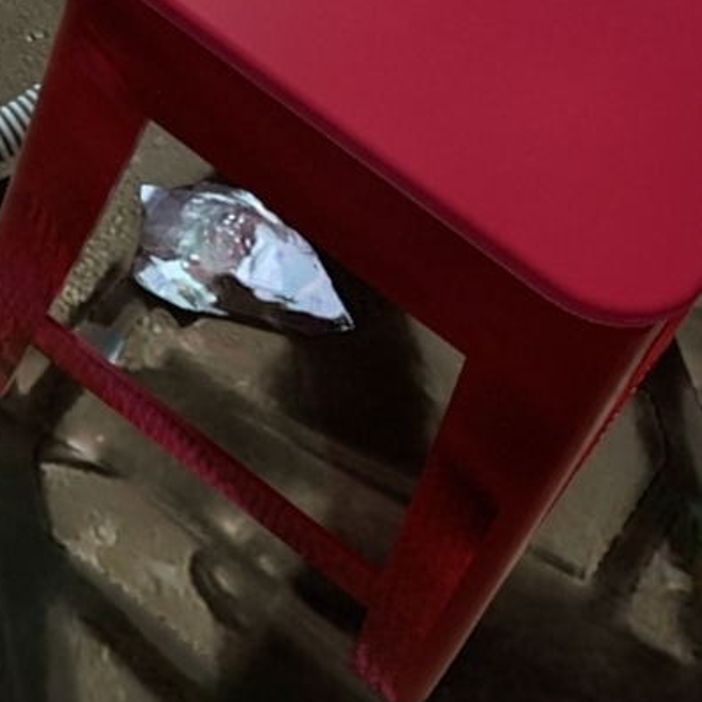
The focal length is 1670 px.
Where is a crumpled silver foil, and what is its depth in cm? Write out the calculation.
Position in the image: (228, 241)
Edge pixels: (140, 231), (324, 274)
Apparent size = √((324 − 140)² + (274 − 231)²) = 189 px
True size ≈ 14.0 cm
Depth = focal length × true size ÷ apparent size = 1670 × 14.0 ÷ 189 = 123.7 cm
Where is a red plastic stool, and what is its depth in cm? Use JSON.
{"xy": [623, 96], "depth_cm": 78.8}
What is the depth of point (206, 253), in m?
1.22
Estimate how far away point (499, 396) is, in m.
0.81
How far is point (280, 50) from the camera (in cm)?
76.1
